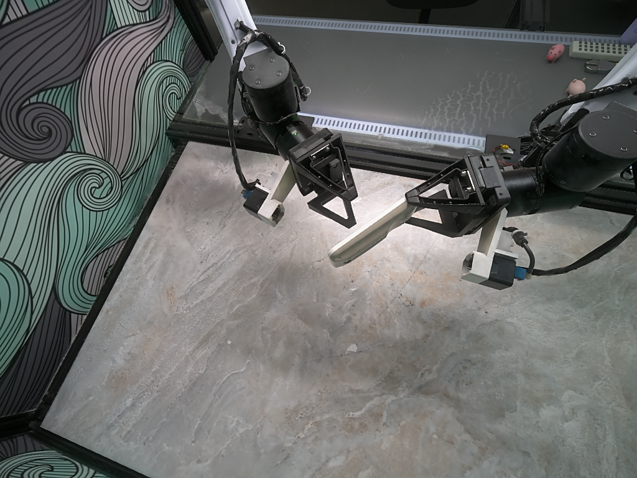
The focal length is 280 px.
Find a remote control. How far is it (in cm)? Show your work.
Location: (348, 244)
Endpoints: (331, 262), (411, 205)
Apparent size = sqrt((411 - 331)^2 + (262 - 205)^2) = 98 px
Physical size: about 12.0 cm
Depth = focal length * physical size / apparent size = 280 * 12.0 / 98 = 34.3 cm
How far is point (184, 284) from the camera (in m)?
0.613
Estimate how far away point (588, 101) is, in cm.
32.9
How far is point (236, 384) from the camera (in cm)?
52.9
